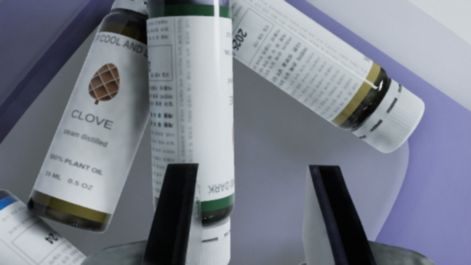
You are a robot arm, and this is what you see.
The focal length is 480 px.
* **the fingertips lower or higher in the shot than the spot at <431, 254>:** higher
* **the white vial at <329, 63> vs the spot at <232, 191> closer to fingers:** the spot at <232, 191>
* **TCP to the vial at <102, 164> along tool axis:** 1.9 centimeters
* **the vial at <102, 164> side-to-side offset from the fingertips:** left: 4.1 centimeters
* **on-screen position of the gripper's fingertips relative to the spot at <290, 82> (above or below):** below
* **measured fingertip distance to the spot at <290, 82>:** 4.8 centimeters
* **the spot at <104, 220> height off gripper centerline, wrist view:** down: 1.8 centimeters
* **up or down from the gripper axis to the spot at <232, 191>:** down
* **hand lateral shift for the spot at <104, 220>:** left: 4.2 centimeters
